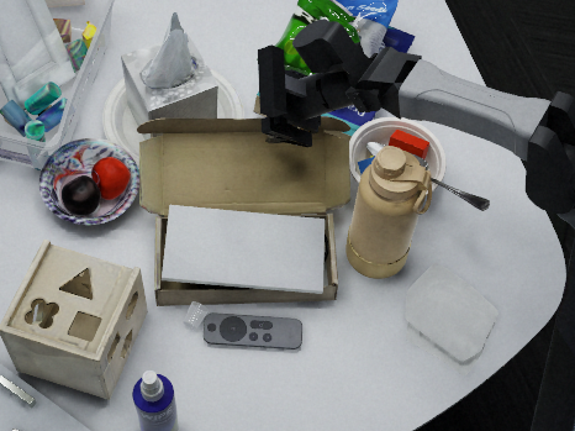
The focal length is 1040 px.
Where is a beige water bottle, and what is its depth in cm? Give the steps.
Location: (388, 221)
Edges: (352, 216), (413, 232)
Size in the image = √((413 − 352)² + (232 − 216)²) = 63 px
True size ≈ 8.9 cm
Depth = focal length × true size / size in the image = 1040 × 8.9 / 63 = 146.9 cm
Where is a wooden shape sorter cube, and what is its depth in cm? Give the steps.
Location: (63, 342)
Edges: (53, 382), (92, 257)
Size in the image = √((92 − 53)² + (382 − 257)²) = 131 px
True size ≈ 18.4 cm
Depth = focal length × true size / size in the image = 1040 × 18.4 / 131 = 146.1 cm
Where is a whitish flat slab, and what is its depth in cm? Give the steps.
Location: (462, 330)
Edges: (407, 291), (485, 343)
Size in the image = √((485 − 407)² + (343 − 291)²) = 94 px
True size ≈ 13.6 cm
Depth = focal length × true size / size in the image = 1040 × 13.6 / 94 = 150.5 cm
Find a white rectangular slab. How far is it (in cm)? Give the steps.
Location: (201, 248)
Edges: (165, 242), (324, 257)
Size in the image = √((324 − 165)² + (257 − 242)²) = 160 px
True size ≈ 23.0 cm
Depth = focal length × true size / size in the image = 1040 × 23.0 / 160 = 149.5 cm
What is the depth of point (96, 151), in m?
1.62
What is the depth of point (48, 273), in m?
1.38
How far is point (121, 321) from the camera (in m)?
1.36
